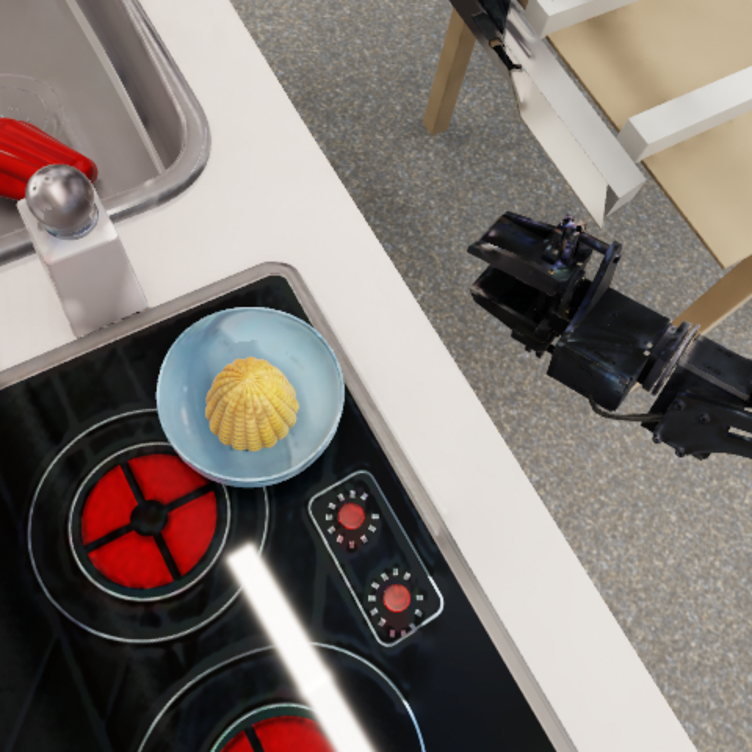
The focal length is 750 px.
Jaw opening for the yellow corn seen at column 246, row 417?
Answer: 3.8cm
2cm of clearance, enough for the shaker seen at column 63, row 201?
Answer: Nope
How far apart, point to point, are the shaker seen at column 63, row 201 and the yellow corn seen at column 246, row 417?
Answer: 10.7cm
